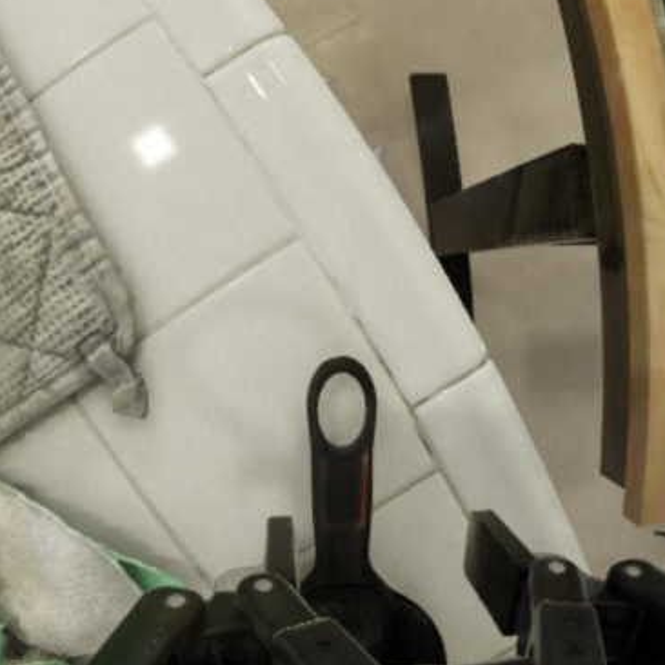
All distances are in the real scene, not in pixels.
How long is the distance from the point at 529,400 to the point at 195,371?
1.115 metres

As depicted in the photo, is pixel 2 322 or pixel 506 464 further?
pixel 506 464

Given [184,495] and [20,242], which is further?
[184,495]

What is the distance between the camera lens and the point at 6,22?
193 millimetres

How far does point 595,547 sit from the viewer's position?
4.169 feet

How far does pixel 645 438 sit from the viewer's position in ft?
1.423

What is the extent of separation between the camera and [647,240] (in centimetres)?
41.5

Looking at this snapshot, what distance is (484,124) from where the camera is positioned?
1142 mm

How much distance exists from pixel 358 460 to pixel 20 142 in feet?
0.579

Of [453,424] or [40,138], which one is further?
[453,424]

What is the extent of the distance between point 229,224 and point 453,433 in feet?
0.404

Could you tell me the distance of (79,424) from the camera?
8.39 inches

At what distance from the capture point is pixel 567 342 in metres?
1.207

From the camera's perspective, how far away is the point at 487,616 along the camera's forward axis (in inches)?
9.53

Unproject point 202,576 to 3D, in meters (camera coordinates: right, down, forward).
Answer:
(-0.056, 0.105, 0.225)

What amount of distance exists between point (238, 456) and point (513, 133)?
113.4 cm

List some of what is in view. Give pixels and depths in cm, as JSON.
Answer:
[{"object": "green gray cloth", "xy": [9, 540], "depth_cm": 19.6}]

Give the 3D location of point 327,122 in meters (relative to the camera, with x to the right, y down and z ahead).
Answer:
(-0.001, -0.082, 0.211)
